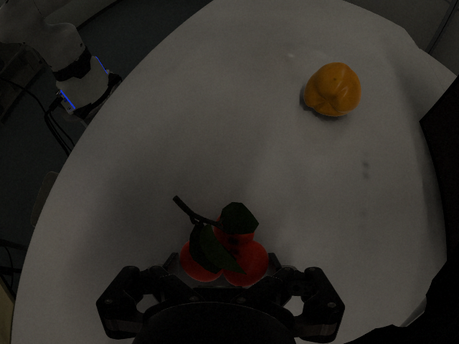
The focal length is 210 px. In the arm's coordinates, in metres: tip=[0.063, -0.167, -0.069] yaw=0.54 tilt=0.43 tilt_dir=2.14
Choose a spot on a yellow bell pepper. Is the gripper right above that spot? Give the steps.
Yellow bell pepper: pixel (330, 95)
Spot straight below the gripper: (223, 258)
Error right in the picture ≈ 0.140 m
Error up in the picture ≈ 0.185 m
Picture right, in the arm's axes = (cos(yaw), sin(yaw)) = (cos(0.54), sin(0.54)) = (0.858, 0.514)
Picture up, in the arm's axes = (-sin(yaw), cos(yaw)) = (-0.514, 0.858)
Move = error right × picture right + error up × picture up = 0.140 × (0.858, 0.514) + 0.185 × (-0.514, 0.858) = (0.025, 0.231) m
Target = tip + move = (0.063, -0.167) + (0.025, 0.231) = (0.088, 0.064) m
Distance to move = √(0.025² + 0.231²) = 0.232 m
Lined up (within 0.02 m)? 0.232 ≥ 0.02, so no
